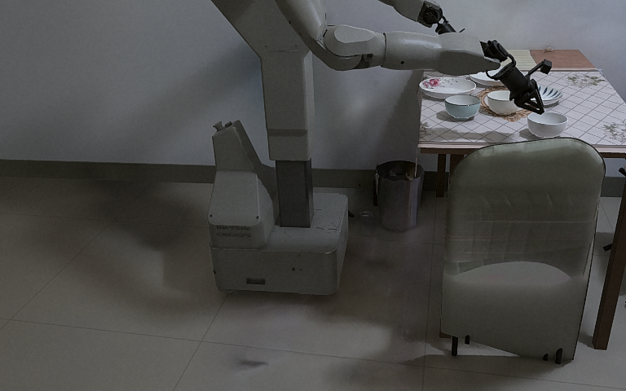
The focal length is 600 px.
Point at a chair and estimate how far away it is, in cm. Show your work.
Position in the image: (544, 197)
Edge pixels: (444, 241), (593, 252)
Size in pixels = √((593 − 444)² + (252 − 241)²) = 149 px
Real size ≈ 41.1 cm
Distance from the camera = focal length × real size ÷ size in pixels = 600 × 41.1 ÷ 149 = 165.5 cm
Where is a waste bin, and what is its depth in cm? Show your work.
Position in the image: (401, 206)
Edge pixels: (399, 160), (399, 230)
Size in pixels = 230 − 160 = 70 px
Real size ≈ 34.2 cm
Distance from the camera = focal length × real size ÷ size in pixels = 600 × 34.2 ÷ 70 = 293.1 cm
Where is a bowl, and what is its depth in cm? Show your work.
Position in the image: (461, 103)
Edge pixels: (445, 107), (480, 107)
Size in pixels = 480 − 445 = 35 px
Real size ≈ 11.2 cm
Distance from the camera = focal length × real size ÷ size in pixels = 600 × 11.2 ÷ 35 = 192.0 cm
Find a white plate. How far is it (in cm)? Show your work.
Position in the image: (436, 89)
Edge pixels: (420, 87), (475, 87)
Size in pixels = 475 − 420 = 55 px
Real size ≈ 20.5 cm
Distance from the camera = focal length × real size ÷ size in pixels = 600 × 20.5 ÷ 55 = 223.6 cm
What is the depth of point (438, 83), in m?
2.319
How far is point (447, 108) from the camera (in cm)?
198.3
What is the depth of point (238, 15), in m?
2.031
